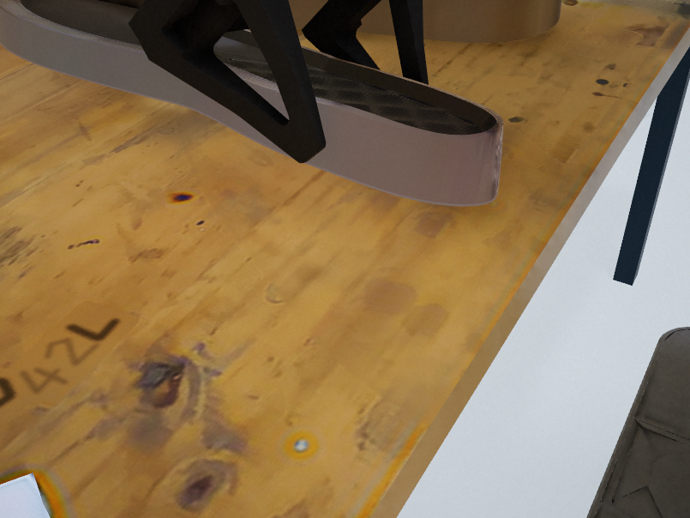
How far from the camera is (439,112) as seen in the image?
316 mm

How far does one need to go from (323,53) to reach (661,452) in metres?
0.66

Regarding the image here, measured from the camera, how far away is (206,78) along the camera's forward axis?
11.49 inches

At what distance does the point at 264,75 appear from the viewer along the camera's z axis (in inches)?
13.01

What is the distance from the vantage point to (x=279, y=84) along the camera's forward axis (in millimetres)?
279

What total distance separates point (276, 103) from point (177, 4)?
52 millimetres

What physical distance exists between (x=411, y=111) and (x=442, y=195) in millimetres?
47

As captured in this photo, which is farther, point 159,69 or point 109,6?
point 109,6

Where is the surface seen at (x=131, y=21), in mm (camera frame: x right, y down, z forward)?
(-83, -93, 297)

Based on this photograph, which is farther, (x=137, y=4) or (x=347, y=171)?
(x=137, y=4)

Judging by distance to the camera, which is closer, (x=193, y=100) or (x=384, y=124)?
(x=384, y=124)

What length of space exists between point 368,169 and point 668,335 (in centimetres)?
79.7

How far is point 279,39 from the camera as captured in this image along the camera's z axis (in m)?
0.27

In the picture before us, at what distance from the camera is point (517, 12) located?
429mm

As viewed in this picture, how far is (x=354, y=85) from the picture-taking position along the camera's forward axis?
1.098 ft

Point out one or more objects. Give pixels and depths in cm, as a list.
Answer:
- shoe sole (388, 116): 30.5 cm

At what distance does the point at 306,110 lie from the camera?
278mm

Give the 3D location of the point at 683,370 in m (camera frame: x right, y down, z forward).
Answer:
(0.397, 0.130, 0.929)
